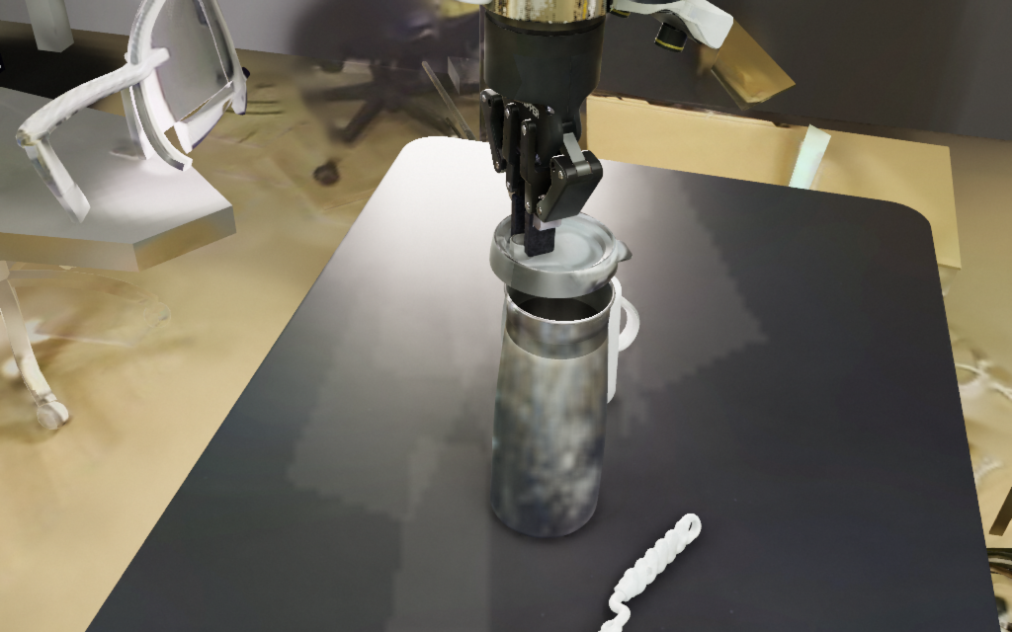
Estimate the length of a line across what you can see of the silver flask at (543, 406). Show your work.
Real size ≈ 8.8 cm
Opposite edges: (495, 403), (606, 411)
Size in pixels = √((606 - 495)² + (411 - 403)²) = 111 px
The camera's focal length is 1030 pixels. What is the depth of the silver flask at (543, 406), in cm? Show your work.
Distance from the camera = focal length × real size / size in pixels = 1030 × 8.8 / 111 = 81.7 cm
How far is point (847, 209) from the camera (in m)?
1.301
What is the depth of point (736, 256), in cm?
121.1
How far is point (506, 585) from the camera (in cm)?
82.9
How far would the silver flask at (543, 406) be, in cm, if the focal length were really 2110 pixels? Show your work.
Distance from the camera = focal length × real size / size in pixels = 2110 × 8.8 / 111 = 167.3 cm
